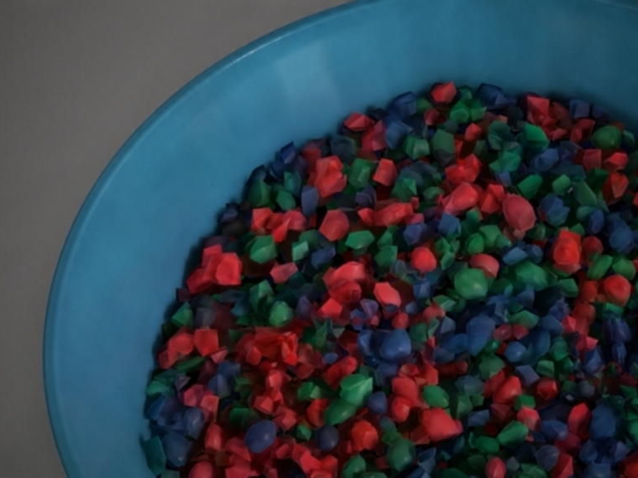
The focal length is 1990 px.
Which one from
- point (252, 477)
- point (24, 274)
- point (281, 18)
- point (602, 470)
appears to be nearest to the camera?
point (602, 470)

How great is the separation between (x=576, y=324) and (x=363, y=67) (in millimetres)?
79

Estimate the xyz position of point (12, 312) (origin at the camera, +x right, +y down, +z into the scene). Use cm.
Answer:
(-7.5, 1.8, 48.5)

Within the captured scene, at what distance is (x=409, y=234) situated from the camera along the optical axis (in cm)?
42.1

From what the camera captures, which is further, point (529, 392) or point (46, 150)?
point (46, 150)

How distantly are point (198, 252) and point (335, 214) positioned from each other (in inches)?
1.33

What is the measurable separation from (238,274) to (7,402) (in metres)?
0.074

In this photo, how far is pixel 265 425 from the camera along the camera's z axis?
40.6 cm

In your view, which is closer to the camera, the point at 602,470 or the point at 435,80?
the point at 602,470

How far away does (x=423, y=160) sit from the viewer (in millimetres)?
448

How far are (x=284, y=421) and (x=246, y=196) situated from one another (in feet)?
0.210

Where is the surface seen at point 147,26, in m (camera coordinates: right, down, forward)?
(-0.046, -0.058, 0.539)

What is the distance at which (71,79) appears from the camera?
530mm

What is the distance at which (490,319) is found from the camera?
16.13 inches

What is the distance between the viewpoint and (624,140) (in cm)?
44.9

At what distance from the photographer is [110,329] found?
0.418 meters

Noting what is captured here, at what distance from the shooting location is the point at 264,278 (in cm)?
43.7
